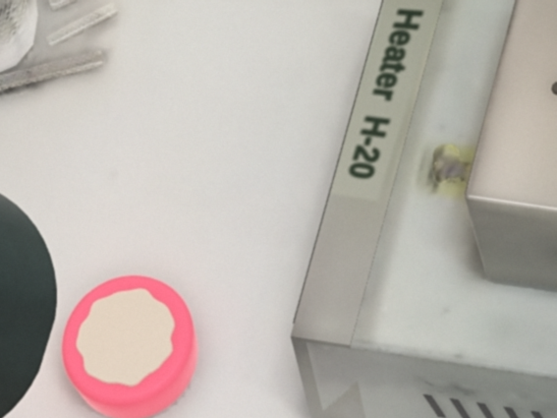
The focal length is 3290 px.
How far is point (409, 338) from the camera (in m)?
1.051
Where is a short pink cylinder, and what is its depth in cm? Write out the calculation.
Position in the image: (154, 401)
Opposite edges: (107, 281), (152, 414)
Size in the image = sqrt((152 - 107)^2 + (414 - 281)^2) = 140 px
Real size ≈ 5.0 cm
Distance from the camera = focal length * real size / size in the image = 3290 * 5.0 / 140 = 117.5 cm
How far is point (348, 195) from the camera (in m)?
1.076
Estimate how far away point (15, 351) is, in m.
0.505
